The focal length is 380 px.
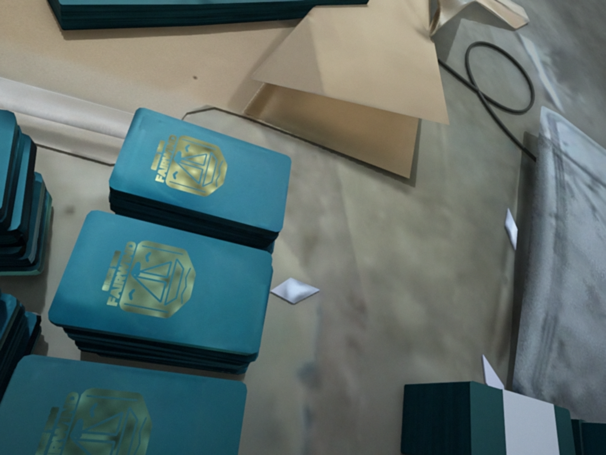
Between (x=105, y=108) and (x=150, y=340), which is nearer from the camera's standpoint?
(x=150, y=340)

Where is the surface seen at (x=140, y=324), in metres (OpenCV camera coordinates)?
(-0.069, 0.041, 0.160)

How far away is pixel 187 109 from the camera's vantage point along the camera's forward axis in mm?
299

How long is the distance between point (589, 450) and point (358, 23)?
416 millimetres

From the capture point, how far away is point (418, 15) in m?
0.492

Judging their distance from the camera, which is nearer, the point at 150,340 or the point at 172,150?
the point at 150,340

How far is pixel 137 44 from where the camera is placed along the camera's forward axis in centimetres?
30.5

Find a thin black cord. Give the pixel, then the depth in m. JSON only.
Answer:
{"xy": [479, 93], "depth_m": 0.475}

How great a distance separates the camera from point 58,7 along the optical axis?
0.270m

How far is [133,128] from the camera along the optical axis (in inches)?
7.62

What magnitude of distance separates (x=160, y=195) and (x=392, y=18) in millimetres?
389

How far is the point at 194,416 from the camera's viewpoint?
0.155 meters

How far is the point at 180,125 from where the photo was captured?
205 millimetres

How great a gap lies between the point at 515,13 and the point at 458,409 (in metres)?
0.637

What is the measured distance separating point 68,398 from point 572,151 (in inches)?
21.08

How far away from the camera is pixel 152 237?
0.578 ft

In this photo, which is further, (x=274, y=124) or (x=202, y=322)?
(x=274, y=124)

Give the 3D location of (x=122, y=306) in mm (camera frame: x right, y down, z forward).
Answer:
(-76, 33, 160)

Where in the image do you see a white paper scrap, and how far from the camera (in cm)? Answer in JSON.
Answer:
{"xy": [290, 288], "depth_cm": 27.5}
